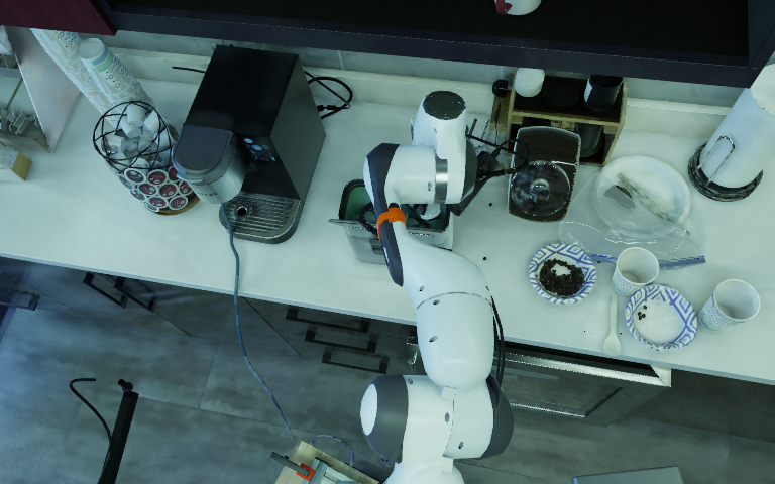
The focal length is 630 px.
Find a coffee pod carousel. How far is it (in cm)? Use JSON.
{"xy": [165, 197], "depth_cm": 158.7}
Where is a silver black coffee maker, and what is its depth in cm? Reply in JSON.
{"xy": [269, 148], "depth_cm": 139.6}
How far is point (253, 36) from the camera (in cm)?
107.9
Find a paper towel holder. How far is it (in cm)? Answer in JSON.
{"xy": [693, 173], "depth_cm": 153.8}
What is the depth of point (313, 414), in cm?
228.3
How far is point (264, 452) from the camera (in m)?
2.249
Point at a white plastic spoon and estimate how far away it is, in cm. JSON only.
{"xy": [612, 350], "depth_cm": 141.5}
